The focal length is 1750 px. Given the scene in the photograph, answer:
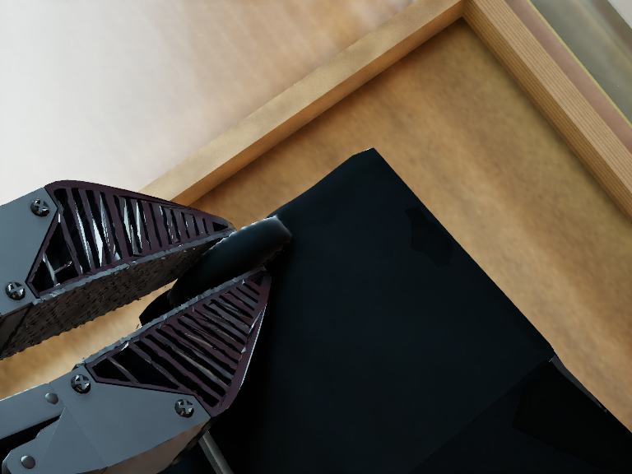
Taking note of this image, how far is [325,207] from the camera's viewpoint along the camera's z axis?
0.445 m

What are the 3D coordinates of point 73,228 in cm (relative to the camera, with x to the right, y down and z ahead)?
(-5.6, -0.2, 40.6)

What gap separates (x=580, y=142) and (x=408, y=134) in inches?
2.12

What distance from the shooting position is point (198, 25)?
1.868 ft

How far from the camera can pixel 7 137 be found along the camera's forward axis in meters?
0.556

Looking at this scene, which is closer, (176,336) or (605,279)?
(176,336)

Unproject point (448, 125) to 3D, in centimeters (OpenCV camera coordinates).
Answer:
(4.2, -3.5, 55.5)

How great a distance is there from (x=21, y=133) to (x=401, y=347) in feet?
0.614

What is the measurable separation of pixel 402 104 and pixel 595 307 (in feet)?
0.290

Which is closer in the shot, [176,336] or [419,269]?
[176,336]

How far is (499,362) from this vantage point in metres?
0.412

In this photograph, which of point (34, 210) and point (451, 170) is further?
point (451, 170)

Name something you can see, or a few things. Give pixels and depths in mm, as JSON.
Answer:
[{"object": "wooden tray wall", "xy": [397, 30], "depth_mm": 545}]

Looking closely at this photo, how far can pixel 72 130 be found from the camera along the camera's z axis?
0.558 metres

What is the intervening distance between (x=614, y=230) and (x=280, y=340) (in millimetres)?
157

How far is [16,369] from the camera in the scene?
52.8cm

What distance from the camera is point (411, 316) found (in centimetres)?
42.5

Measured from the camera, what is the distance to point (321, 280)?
0.436 meters
